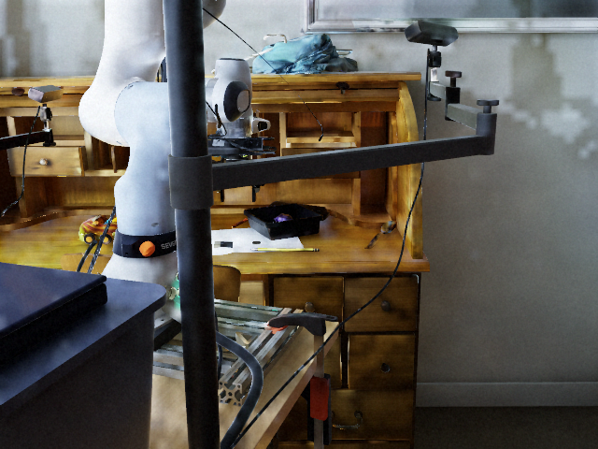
Prompt: Distance of the spot at (330,421) relative to the black square tray seen at (259,223) in metres? Roughly is fine. Reply in plain English.
Response: Around 0.7m, point to point.

Prompt: What is the true 3D distance from the spot at (91,237) to the wooden furniture seen at (320,96) in metres? Roughly is fine. Reply in plain English.
Response: My estimate is 0.7m.

Prompt: Work out how far the blue cloth seen at (314,54) is from the camera's viewpoint. Give it in metres. Roughly is fine. Reply in plain English.
Response: I'd estimate 1.7m.

Prompt: need distance the pedestal drawer seen at (368,366) to the blue cloth seen at (314,54)
Give it in metres. Roughly is fine. Reply in plain English.
Response: Best guess: 0.8m.

Prompt: Give an estimate of the distance between the spot at (462,300) and the spot at (32,259). Give it in metres. Roughly is fine. Reply in plain English.
Response: Straight line: 1.4m.

Prompt: Tell me the distance between the camera and the black square tray seen at (259,223). Give it in metres. Roughly is fine. Reply in plain English.
Response: Roughly 1.6m.

Prompt: Is the pedestal drawer seen at (368,366) at less than 4m from the camera? Return a boolean.
Response: true

Prompt: Say the depth of the spot at (32,259). Give it in metres. Roughly is fine. Reply in plain English.
Response: About 1.5m.

